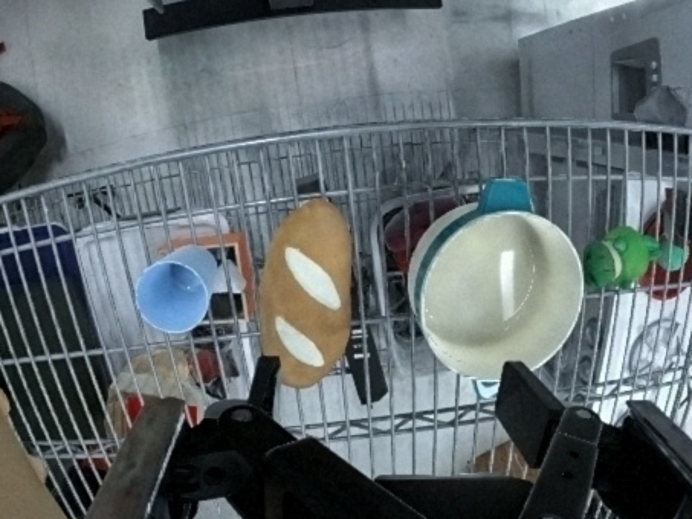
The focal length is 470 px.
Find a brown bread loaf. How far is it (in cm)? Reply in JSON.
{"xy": [310, 283], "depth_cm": 30.3}
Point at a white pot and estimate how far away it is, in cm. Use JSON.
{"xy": [471, 299], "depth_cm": 35.8}
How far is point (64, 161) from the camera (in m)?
1.006
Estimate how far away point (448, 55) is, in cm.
89.3
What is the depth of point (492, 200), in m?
0.276
